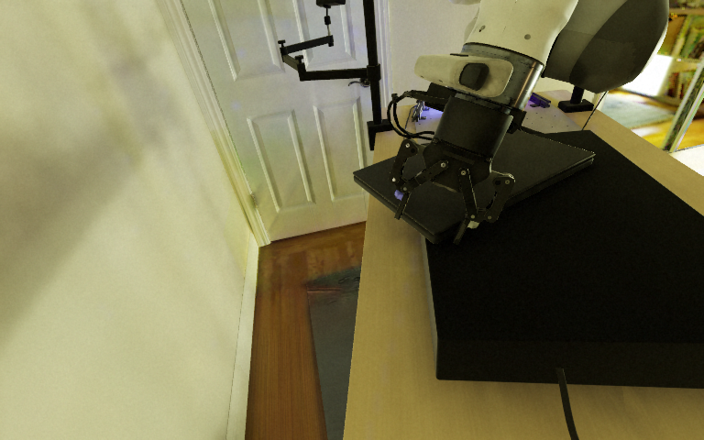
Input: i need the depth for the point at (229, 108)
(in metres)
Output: Its depth is about 1.6 m.
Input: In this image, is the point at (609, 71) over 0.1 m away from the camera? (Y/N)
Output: Y
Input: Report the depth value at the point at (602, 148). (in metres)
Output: It's roughly 0.6 m from the lens.
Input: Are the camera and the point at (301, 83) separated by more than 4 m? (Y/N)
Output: N
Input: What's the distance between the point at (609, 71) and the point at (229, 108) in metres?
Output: Somewhere around 1.6 m.
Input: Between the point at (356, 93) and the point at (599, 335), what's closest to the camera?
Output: I'd say the point at (599, 335).
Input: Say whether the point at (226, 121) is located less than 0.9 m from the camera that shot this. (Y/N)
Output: N
